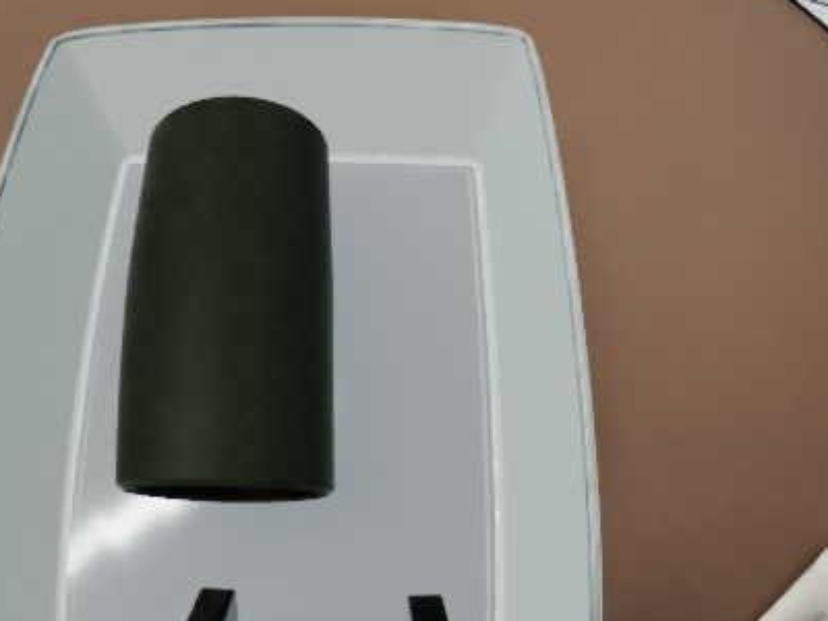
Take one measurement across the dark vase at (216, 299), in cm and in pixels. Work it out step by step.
Real size ≈ 8.6 cm
Endpoints: (124, 299), (332, 299)
Size in pixels = 332 − 124 = 208 px
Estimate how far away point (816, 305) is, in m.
0.322
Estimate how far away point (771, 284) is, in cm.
32.8
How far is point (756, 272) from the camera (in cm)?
33.2
